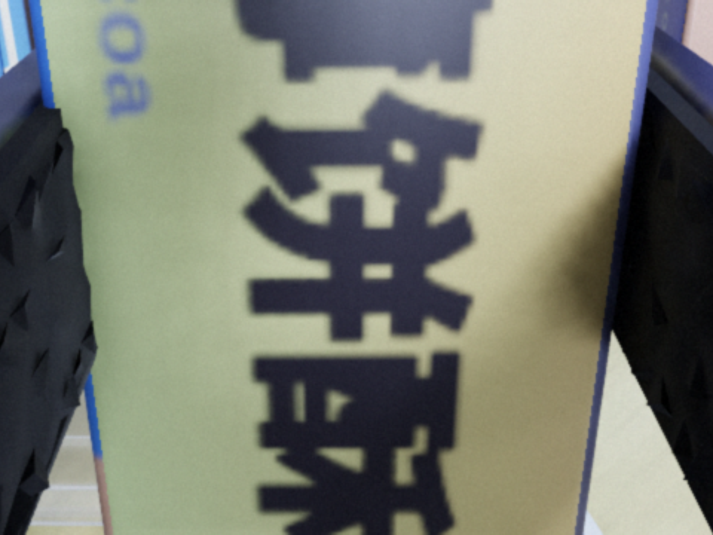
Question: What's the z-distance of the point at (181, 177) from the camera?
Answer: The point at (181, 177) sits about 0.070 m away.

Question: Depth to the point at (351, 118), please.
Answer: Its depth is about 0.069 m.

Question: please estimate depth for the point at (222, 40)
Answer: It's about 0.066 m away.

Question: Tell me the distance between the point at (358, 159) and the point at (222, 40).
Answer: Roughly 0.014 m in a straight line.

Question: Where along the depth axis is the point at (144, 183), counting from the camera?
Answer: Approximately 0.070 m.

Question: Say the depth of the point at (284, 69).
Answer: Maybe 0.067 m.

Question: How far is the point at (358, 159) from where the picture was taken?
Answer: Looks like 0.070 m.

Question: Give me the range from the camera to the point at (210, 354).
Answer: 0.077 m from the camera.

